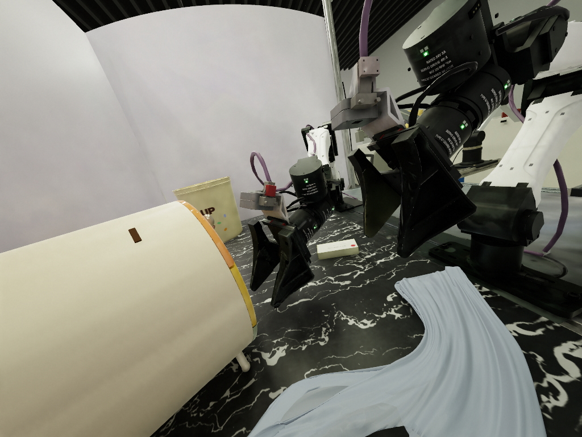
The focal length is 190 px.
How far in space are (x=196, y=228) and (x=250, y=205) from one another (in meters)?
0.082

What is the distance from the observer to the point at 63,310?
0.141 meters

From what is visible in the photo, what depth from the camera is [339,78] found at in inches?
40.63

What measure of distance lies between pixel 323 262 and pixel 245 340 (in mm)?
301

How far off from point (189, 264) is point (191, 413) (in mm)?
211

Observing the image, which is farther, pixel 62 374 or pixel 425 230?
pixel 425 230

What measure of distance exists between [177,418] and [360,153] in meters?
0.413

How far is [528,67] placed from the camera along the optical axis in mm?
193

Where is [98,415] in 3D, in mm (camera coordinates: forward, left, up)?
(138, 139, -142)

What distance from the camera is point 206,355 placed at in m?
0.191

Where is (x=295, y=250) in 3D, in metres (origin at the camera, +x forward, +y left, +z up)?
(0.285, -0.007, -0.047)

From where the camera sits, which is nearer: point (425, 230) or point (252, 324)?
point (425, 230)

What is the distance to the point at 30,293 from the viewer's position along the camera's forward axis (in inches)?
5.53

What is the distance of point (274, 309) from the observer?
37.8cm

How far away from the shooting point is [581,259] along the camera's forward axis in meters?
0.324

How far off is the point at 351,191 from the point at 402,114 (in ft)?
1.763

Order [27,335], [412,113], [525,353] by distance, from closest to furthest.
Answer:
[27,335] → [412,113] → [525,353]

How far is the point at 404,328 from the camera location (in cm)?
28.3

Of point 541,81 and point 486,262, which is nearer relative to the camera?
point 486,262

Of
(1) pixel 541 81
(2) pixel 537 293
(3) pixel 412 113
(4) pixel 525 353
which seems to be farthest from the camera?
(1) pixel 541 81

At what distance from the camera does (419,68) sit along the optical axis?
0.196 meters

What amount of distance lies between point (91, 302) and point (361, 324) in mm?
326

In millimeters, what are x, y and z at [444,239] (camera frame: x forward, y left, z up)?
(467, -373, -52)
